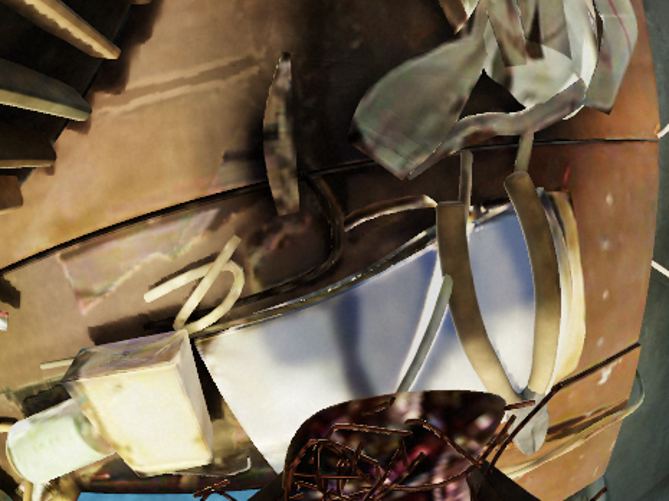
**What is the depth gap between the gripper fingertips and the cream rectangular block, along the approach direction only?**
The cream rectangular block is 0.020 m ahead.

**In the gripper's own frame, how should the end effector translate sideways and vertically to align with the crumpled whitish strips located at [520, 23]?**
The alignment correction needed for the crumpled whitish strips located at [520, 23] in the gripper's own frame is 0.057 m to the right and 0.154 m up.

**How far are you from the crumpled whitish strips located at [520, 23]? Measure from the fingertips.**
About 0.179 m from the crumpled whitish strips located at [520, 23].

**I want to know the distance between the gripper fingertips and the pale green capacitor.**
0.148 m, roughly.

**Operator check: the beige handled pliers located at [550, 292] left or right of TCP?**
I'd say right.

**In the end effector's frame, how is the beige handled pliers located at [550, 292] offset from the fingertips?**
In the gripper frame, the offset from the fingertips to the beige handled pliers located at [550, 292] is 0.079 m to the right, 0.032 m up and 0.081 m forward.

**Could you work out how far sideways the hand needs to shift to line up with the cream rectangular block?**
0.097 m to the left, approximately.

